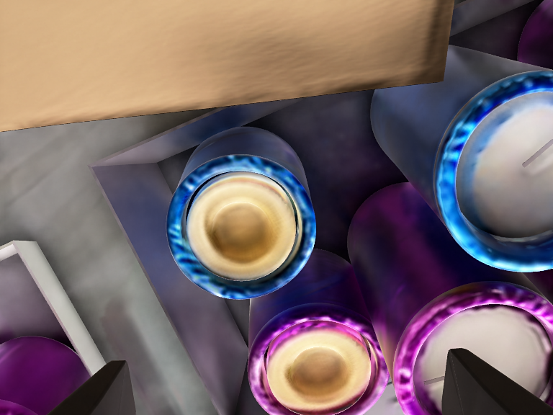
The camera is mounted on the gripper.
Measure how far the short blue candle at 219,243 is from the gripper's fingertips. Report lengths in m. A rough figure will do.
0.11 metres
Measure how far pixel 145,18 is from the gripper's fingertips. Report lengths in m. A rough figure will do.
0.09 metres
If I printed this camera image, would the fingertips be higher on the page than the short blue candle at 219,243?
no
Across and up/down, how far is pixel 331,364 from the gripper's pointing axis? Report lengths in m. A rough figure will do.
0.02 metres to the right; 0.08 metres down
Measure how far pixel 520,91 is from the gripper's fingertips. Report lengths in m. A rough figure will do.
0.09 metres
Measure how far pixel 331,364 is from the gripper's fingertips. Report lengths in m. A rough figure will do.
0.13 metres
